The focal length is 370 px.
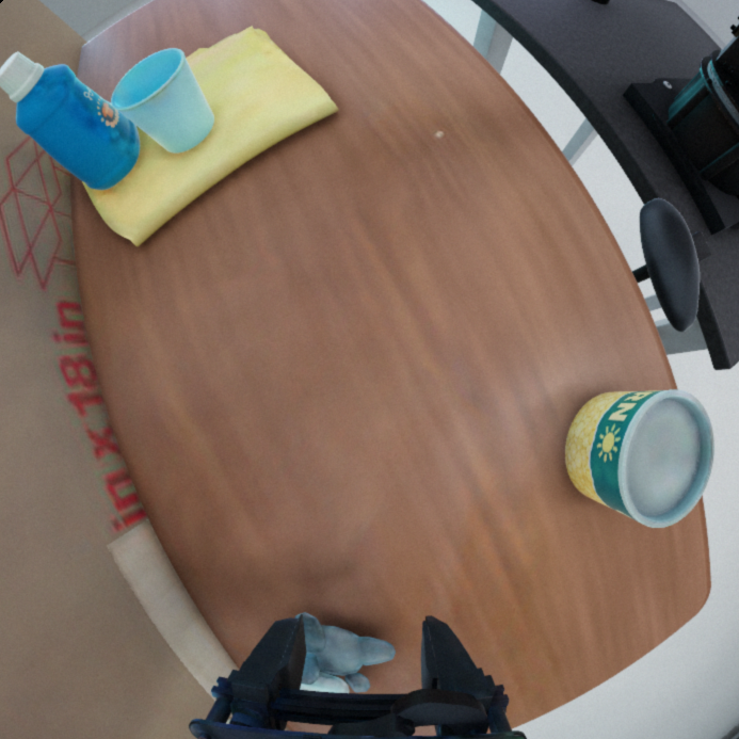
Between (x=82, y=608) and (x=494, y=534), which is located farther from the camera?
(x=494, y=534)

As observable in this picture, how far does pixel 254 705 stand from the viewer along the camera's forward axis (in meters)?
0.078

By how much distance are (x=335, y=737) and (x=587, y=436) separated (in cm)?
16.8

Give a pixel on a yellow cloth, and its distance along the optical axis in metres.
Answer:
[256,68], 0.201 metres

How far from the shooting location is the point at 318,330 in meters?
0.194

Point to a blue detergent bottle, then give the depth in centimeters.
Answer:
(92,154), 15.8 centimeters

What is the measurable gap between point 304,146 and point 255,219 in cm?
5.7

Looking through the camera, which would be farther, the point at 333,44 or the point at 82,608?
the point at 333,44

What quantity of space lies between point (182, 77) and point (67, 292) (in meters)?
0.157

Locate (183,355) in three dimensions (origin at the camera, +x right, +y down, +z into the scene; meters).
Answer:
(-0.108, -0.009, 0.197)

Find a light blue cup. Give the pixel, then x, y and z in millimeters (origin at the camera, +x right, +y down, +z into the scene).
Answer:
(164, 91), at (-111, -150, 139)

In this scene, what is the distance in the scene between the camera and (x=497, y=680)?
175 mm

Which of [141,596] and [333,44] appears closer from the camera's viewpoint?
[141,596]

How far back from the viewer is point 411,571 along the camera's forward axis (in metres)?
0.183

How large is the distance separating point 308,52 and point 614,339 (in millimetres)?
296

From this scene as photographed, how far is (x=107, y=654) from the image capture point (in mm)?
110

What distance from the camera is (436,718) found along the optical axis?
71 millimetres

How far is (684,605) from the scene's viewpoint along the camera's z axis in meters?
0.169

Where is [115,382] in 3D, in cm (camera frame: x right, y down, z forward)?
(-16.2, 0.7, 19.8)

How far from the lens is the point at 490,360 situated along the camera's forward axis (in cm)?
18.9
